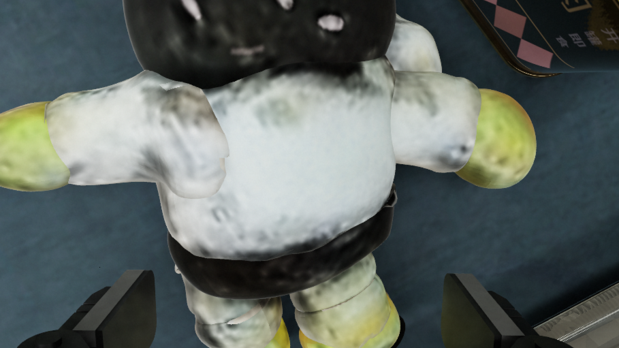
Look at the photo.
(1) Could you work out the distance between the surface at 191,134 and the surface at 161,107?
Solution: Looks like 1.2 cm.
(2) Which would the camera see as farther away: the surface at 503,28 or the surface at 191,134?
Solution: the surface at 503,28
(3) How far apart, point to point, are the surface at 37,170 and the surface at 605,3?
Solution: Looks like 15.9 cm.
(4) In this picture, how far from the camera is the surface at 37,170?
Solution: Close to 14.2 cm.
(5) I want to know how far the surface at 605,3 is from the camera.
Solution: Close to 12.0 cm.
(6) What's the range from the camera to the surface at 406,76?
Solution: 15.8 cm, roughly.
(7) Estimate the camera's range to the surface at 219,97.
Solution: Estimated at 13.4 cm.
